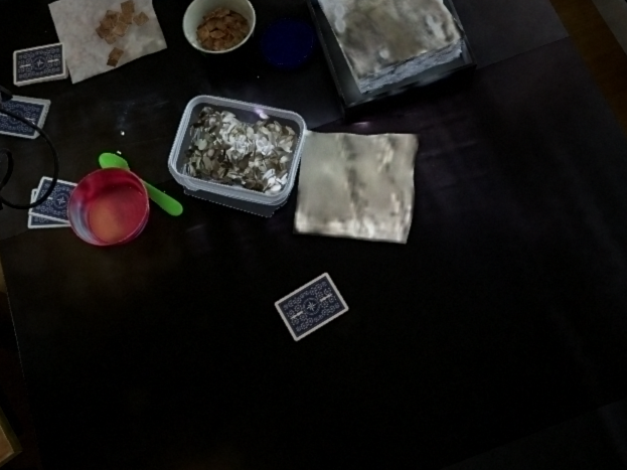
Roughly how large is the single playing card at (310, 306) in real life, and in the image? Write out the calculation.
Actual size ≈ 8.8 cm
Opposite edges: (284, 322), (338, 290)
Apparent size = √((338 - 284)² + (322 - 290)²) = 63 px
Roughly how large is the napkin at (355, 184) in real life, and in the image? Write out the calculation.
Actual size ≈ 17.3 cm
Opposite edges: (298, 180), (413, 189)
Apparent size = √((413 - 298)² + (189 - 180)²) = 115 px
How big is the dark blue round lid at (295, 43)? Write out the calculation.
Actual size ≈ 9.1 cm
Opposite edges: (260, 43), (316, 43)
Apparent size = 316 - 260 = 56 px
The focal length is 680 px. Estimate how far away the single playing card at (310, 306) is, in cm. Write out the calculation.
Depth = focal length · actual size / apparent size = 680 · 8.8 / 63 = 95.0 cm
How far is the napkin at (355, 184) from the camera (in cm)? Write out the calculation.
Depth = focal length · actual size / apparent size = 680 · 17.3 / 115 = 102.3 cm
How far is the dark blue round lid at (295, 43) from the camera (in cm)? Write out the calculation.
Depth = focal length · actual size / apparent size = 680 · 9.1 / 56 = 110.5 cm
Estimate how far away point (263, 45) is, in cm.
110.3
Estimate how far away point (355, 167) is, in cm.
103.1
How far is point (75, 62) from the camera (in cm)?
112.1
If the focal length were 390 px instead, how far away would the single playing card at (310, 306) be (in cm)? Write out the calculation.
Depth = focal length · actual size / apparent size = 390 · 8.8 / 63 = 54.5 cm
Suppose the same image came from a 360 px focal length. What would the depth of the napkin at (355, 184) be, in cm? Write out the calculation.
Depth = focal length · actual size / apparent size = 360 · 17.3 / 115 = 54.2 cm
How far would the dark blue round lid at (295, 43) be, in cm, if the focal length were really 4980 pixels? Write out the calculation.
Depth = focal length · actual size / apparent size = 4980 · 9.1 / 56 = 809.2 cm
